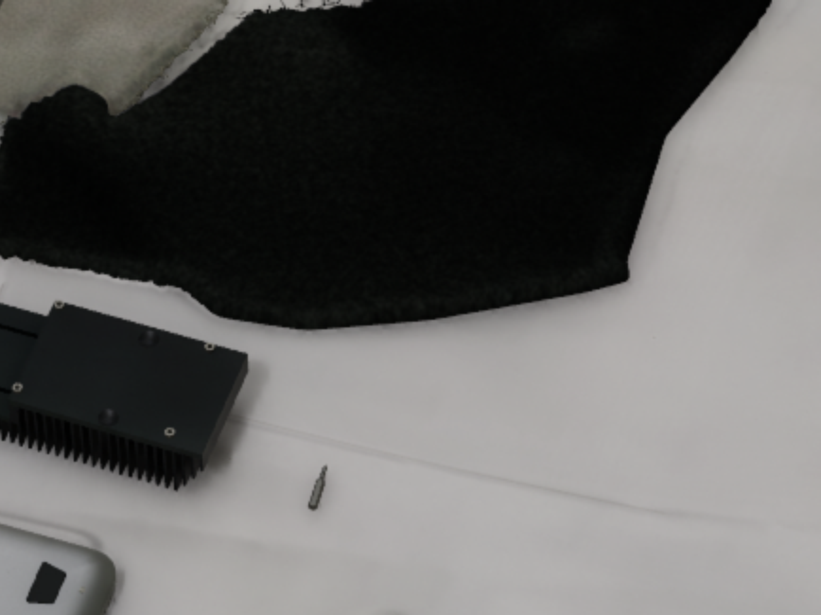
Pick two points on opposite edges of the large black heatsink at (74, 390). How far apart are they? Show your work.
Real size ≈ 6.5 cm
Opposite edges: (56, 455), (97, 312)
Size in pixels = √((97 - 56)² + (455 - 312)²) = 149 px
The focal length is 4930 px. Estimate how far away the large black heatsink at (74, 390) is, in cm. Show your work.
Distance from the camera = focal length × real size / size in pixels = 4930 × 6.5 / 149 = 215.1 cm
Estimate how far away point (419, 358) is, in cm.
216.7
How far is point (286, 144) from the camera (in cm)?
223.3
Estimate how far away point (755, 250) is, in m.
2.182
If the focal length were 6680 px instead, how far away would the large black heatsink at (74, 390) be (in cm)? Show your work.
Distance from the camera = focal length × real size / size in pixels = 6680 × 6.5 / 149 = 291.4 cm
